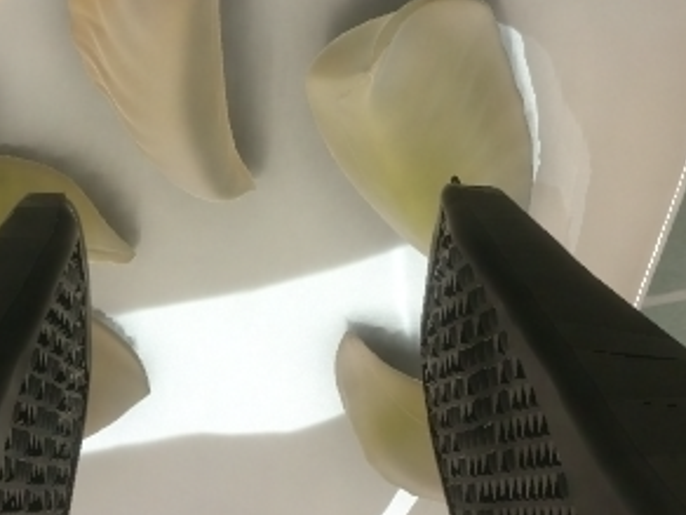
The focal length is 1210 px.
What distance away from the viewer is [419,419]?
23.8 centimetres

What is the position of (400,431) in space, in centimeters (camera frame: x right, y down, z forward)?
(1.1, 3.3, 23.7)

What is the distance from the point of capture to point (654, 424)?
7.9 cm

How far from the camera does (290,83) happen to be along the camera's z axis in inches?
8.44

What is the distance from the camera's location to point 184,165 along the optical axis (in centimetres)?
18.9

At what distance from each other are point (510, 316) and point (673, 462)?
0.023 m

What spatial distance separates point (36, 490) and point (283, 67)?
0.125m

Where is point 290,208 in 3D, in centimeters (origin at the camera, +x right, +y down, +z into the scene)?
(-1.0, -0.9, 22.8)

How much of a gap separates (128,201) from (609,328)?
0.146m

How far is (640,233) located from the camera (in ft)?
0.725

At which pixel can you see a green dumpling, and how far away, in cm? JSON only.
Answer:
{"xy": [456, 97], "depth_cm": 19.8}

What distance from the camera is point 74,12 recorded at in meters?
0.197

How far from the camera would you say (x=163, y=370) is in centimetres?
24.6

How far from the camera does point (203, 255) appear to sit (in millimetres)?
232
